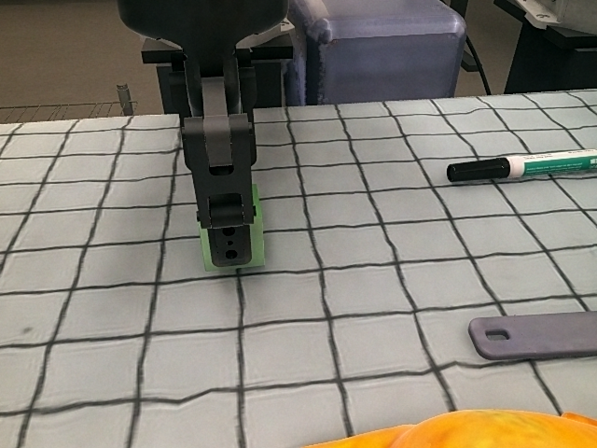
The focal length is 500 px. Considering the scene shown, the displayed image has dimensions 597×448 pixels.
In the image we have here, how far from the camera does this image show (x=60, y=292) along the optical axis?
0.933 ft

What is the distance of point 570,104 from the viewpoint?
1.566 feet

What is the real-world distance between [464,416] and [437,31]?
0.553 metres

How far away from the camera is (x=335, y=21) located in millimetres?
597

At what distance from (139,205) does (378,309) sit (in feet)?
0.599

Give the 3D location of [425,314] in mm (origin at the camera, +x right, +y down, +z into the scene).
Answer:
(69, 49, 271)

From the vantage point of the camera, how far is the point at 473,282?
291 millimetres

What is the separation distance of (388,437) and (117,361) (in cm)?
13.8

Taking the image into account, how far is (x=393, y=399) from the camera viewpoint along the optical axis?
0.757 feet

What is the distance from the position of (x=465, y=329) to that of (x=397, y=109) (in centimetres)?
26.2

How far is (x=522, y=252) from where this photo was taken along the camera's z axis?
31.0cm

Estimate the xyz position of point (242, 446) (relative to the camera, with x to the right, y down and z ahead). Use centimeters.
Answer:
(-2.4, 9.5, 21.2)

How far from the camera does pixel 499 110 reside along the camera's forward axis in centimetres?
46.1

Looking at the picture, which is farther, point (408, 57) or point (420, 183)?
point (408, 57)

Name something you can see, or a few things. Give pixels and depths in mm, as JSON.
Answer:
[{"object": "grey brush", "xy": [558, 339], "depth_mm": 252}, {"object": "marker", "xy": [525, 164], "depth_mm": 369}]

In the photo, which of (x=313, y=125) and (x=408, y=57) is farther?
(x=408, y=57)

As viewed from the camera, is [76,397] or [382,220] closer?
[76,397]

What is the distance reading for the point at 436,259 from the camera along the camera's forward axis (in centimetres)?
30.7
